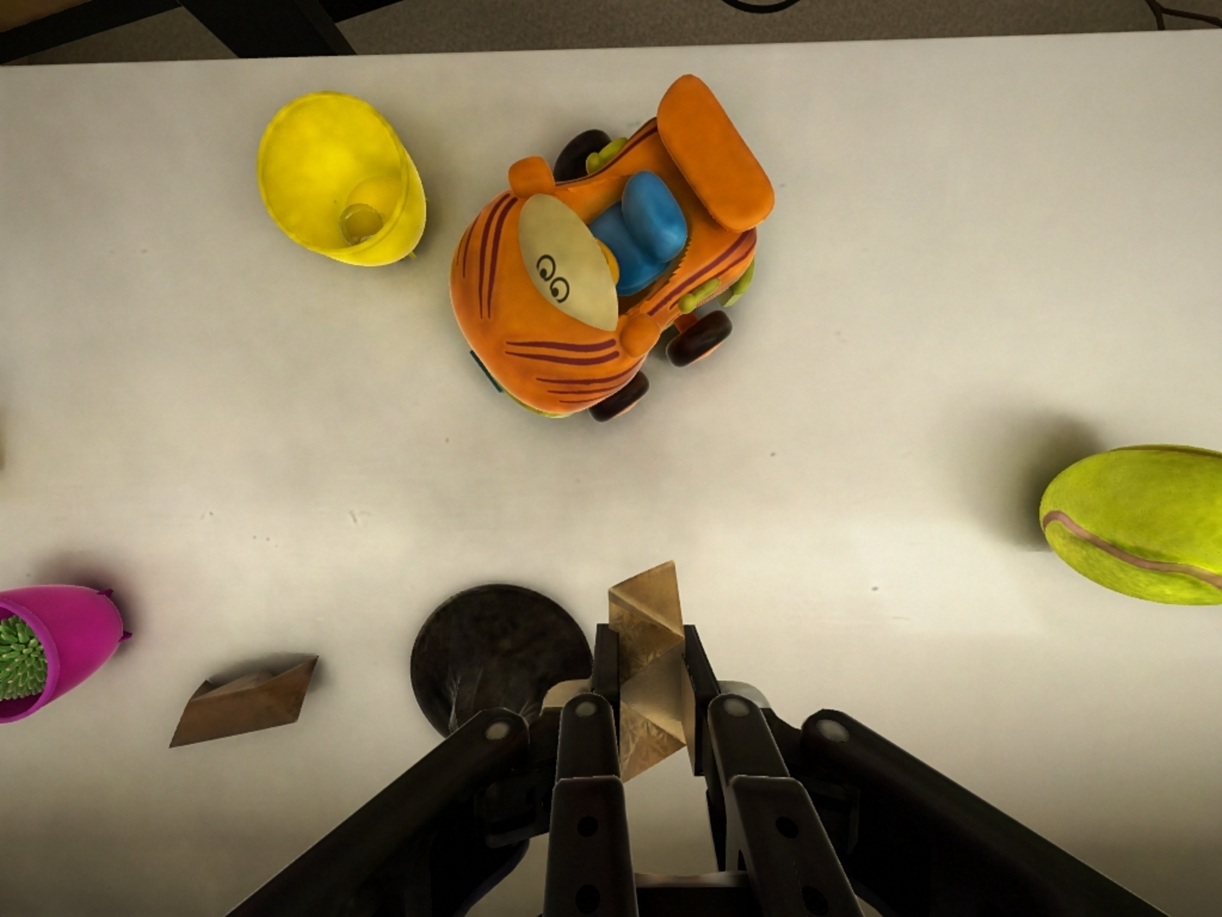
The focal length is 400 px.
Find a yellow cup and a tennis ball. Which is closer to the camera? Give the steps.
Yellow cup: pixel (308, 165), depth ≈ 16.9 cm
Tennis ball: pixel (1137, 533), depth ≈ 14.5 cm
Depths: 14.5 < 16.9
Answer: tennis ball
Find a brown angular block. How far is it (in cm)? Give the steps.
Pixel: (258, 709)
Endpoints: (238, 679), (249, 731)
Size in pixels = √((249 − 238)² + (731 − 679)²) = 53 px
Actual size ≈ 2.6 cm
Depth = focal length × actual size ÷ size in pixels = 400 × 2.6 ÷ 53 = 19.6 cm
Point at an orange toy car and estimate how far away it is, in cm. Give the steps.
Pixel: (683, 203)
Endpoints: (470, 353), (758, 163)
Size in pixels = √((758 − 470)² + (353 − 163)²) = 345 px
Actual size ≈ 11.4 cm
Depth = focal length × actual size ÷ size in pixels = 400 × 11.4 ÷ 345 = 13.2 cm
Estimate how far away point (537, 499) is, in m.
0.197
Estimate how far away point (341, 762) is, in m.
0.213
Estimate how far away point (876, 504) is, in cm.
19.4
